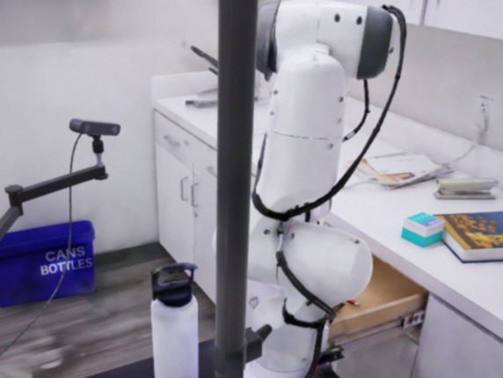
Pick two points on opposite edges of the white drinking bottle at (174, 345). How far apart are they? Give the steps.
Real size ≈ 8.7 cm
Edges: (153, 345), (197, 345)
Size in the image = 197 - 153 = 44 px
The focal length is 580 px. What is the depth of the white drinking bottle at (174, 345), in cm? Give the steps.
Depth = focal length * real size / size in the image = 580 * 8.7 / 44 = 114.7 cm
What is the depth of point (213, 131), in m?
2.31
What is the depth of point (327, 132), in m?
0.79
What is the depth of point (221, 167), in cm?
44.7
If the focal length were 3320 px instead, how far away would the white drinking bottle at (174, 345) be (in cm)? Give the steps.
Depth = focal length * real size / size in the image = 3320 * 8.7 / 44 = 656.5 cm
